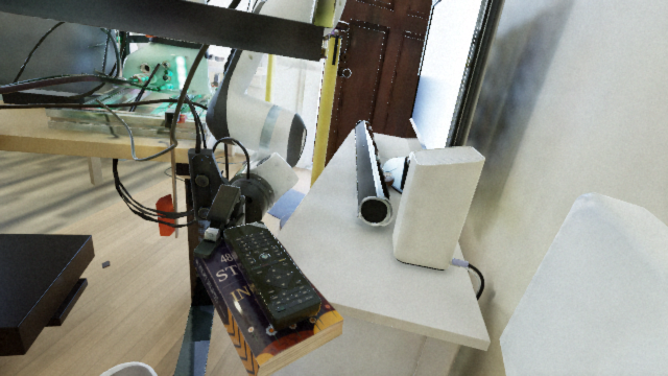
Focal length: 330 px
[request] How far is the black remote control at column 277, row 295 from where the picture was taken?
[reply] About 34.0cm from the camera.
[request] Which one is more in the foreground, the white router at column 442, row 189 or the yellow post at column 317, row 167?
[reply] I'd say the white router.
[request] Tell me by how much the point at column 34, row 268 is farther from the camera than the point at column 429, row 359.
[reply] 47.1cm farther.
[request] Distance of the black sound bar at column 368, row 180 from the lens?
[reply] The depth is 75.9cm.
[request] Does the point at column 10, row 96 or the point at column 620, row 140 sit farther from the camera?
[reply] My answer is the point at column 10, row 96.
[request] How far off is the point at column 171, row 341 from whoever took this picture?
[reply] Maybe 109.4cm.
